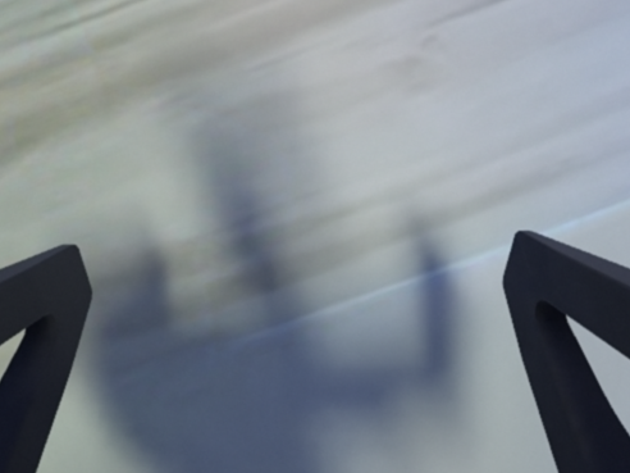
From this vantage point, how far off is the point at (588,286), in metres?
around 0.07 metres
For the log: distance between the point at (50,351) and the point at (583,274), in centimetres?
around 9 centimetres
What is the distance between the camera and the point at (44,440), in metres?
around 0.09 metres
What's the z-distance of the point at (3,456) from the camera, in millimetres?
around 80 millimetres
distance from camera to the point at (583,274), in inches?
around 3 inches
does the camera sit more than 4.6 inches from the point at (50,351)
no
